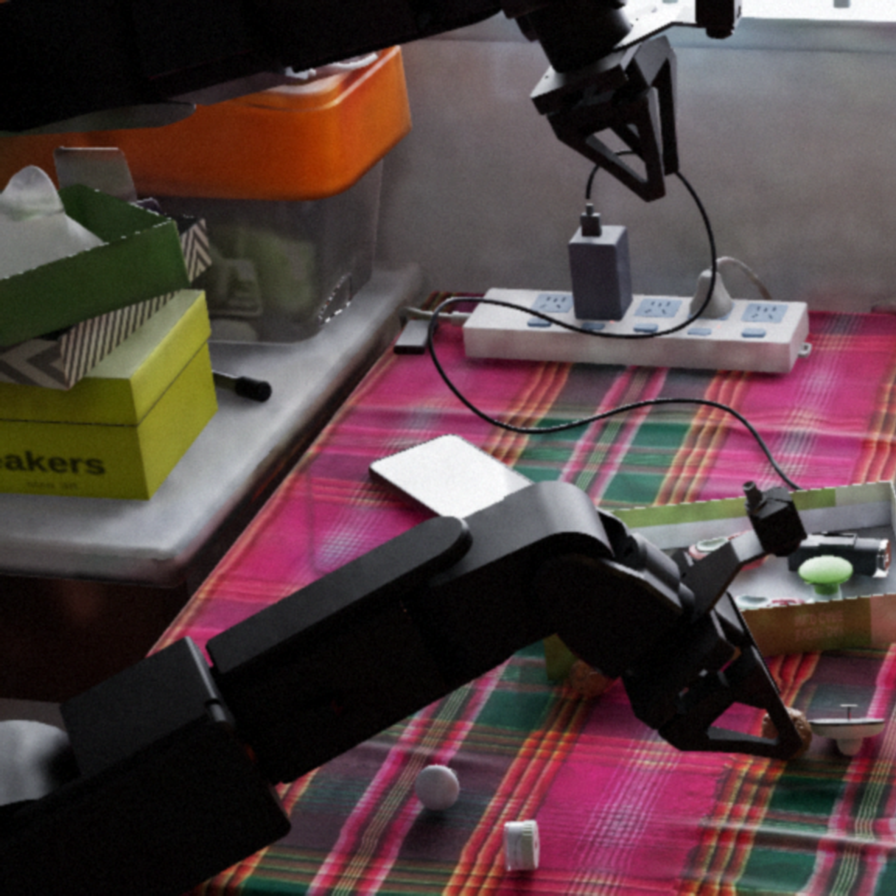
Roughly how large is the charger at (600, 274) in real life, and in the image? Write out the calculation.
Real size ≈ 8.6 cm
Opposite edges: (595, 213), (604, 320)
Apparent size = √((604 − 595)² + (320 − 213)²) = 107 px
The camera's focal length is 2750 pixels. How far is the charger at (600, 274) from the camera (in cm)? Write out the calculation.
Distance = focal length × real size ÷ apparent size = 2750 × 8.6 ÷ 107 = 221.0 cm
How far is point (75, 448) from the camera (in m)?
1.985
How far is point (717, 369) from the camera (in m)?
2.140
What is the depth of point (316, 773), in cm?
167.7
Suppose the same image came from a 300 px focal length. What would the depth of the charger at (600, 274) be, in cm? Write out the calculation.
Distance = focal length × real size ÷ apparent size = 300 × 8.6 ÷ 107 = 24.1 cm
